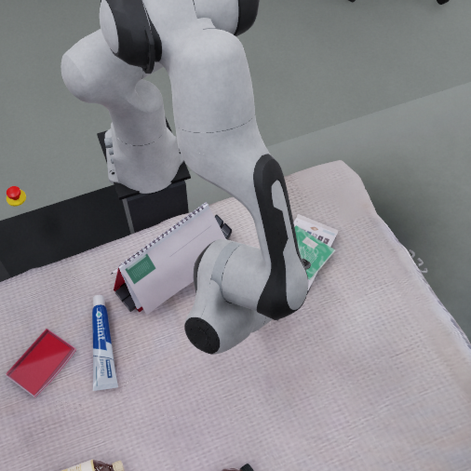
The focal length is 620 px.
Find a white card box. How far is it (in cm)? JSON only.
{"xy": [321, 229], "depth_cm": 130.8}
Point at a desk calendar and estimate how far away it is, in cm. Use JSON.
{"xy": [160, 274], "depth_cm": 120.2}
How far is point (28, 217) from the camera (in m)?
2.101
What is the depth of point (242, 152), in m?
0.826
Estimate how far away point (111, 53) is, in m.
1.085
